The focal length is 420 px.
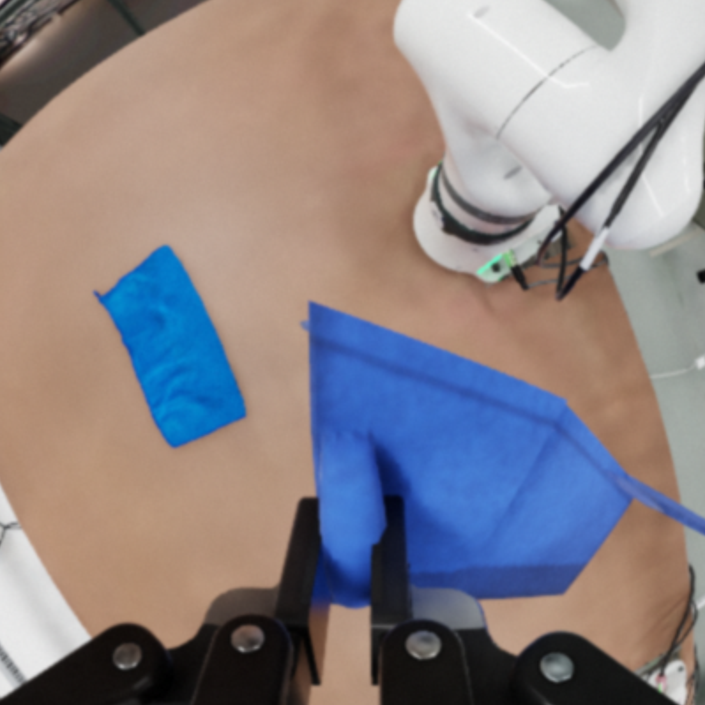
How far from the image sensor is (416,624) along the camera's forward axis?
0.05 metres

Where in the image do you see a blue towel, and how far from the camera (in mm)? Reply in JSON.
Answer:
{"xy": [152, 310], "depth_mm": 610}

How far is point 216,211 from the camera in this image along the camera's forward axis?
2.005 ft

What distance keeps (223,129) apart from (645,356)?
147.9 centimetres

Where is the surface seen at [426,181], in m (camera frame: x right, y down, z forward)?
(0.106, -0.260, 0.593)

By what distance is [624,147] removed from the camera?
184 millimetres

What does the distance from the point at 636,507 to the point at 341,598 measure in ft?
2.36

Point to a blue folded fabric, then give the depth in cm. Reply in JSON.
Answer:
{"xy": [449, 426], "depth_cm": 8.6}

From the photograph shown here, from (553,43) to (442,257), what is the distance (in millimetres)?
372

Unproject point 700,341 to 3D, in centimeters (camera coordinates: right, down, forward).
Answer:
(135.6, -11.1, 126.8)

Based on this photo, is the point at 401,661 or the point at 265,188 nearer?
the point at 401,661

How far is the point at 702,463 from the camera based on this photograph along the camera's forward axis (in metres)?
1.26

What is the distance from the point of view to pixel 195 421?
605mm

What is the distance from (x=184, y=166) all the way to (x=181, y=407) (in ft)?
1.27

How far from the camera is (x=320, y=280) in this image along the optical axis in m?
0.60

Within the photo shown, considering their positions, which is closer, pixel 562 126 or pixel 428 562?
pixel 428 562

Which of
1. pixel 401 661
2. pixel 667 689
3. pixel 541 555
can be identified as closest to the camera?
pixel 401 661

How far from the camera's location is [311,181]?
1.979 feet

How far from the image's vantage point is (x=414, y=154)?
59.5 cm
